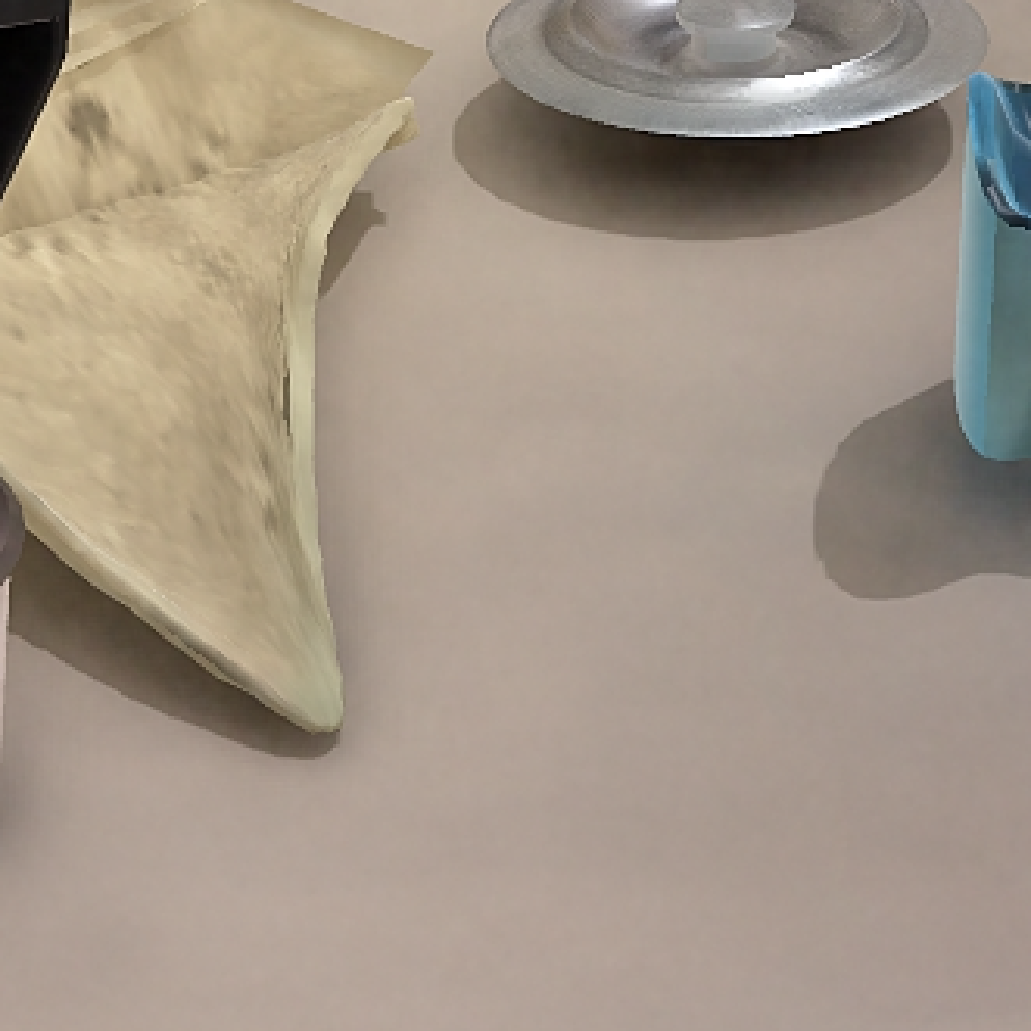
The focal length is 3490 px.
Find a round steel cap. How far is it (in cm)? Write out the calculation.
Pixel: (643, 38)
Edges: (486, 46), (986, 46)
Apparent span = 986 - 486 = 500 px
Real span ≈ 8.5 cm
Depth = focal length · real span / apparent span = 3490 · 8.5 / 500 = 59.3 cm
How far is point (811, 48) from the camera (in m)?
0.61
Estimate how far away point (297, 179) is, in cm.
57.1
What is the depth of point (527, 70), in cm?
60.2
